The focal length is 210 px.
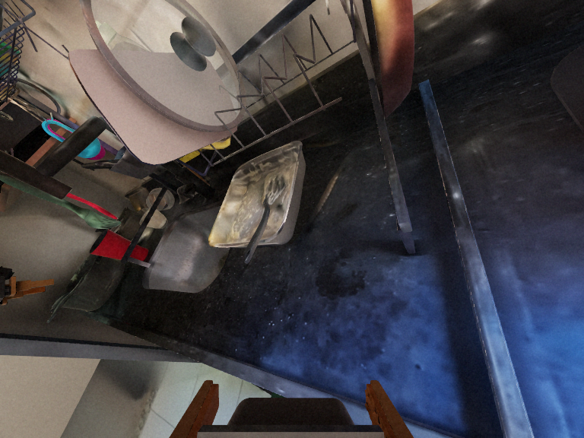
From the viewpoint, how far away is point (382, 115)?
301 millimetres

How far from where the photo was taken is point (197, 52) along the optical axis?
0.265 meters

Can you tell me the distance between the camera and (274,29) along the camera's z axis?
0.332 metres

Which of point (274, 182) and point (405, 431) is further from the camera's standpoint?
point (274, 182)

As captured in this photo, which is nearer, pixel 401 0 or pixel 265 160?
pixel 401 0

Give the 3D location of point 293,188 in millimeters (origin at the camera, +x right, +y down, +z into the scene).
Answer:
(4, -57, 387)

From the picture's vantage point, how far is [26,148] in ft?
1.949

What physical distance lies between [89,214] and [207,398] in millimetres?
759

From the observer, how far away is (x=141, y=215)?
2.850 ft

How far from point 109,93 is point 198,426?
31.4 cm

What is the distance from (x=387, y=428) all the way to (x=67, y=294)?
948mm

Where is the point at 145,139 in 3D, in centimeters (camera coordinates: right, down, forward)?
(-17.8, -9.7, 25.4)

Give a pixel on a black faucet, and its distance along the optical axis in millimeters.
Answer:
[73,149], 453 millimeters

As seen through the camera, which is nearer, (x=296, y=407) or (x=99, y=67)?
(x=296, y=407)

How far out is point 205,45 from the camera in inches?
10.18

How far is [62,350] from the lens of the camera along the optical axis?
0.775 metres

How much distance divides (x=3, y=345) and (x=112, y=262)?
0.379 metres

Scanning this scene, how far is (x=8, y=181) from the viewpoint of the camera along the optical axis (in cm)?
48.6

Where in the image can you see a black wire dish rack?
[402, 217]
